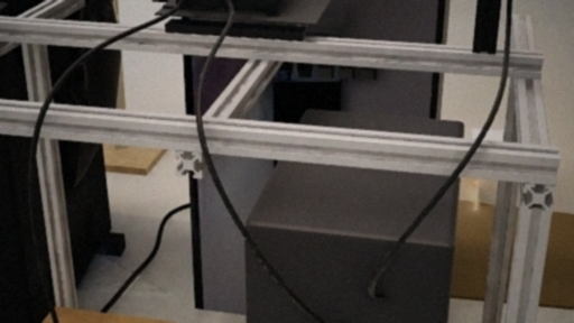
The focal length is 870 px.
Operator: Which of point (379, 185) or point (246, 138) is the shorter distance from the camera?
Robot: Point (246, 138)
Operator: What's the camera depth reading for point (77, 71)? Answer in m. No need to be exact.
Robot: 1.28 meters
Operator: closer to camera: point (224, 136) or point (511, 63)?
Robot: Point (224, 136)
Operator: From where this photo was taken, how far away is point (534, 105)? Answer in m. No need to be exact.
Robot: 0.71 meters
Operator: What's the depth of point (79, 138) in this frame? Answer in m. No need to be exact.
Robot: 0.62 meters
